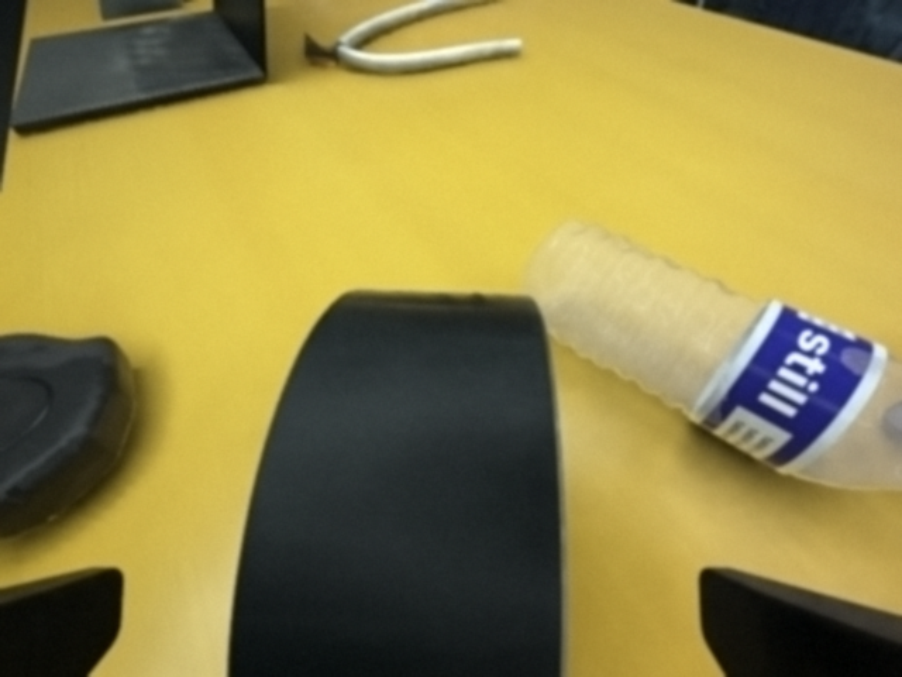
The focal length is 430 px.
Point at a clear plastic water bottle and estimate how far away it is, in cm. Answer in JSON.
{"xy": [799, 385], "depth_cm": 15.4}
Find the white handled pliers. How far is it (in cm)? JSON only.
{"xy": [454, 54], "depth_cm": 50.0}
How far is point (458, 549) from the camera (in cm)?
6.3
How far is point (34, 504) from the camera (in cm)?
16.9
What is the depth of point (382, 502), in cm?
6.5
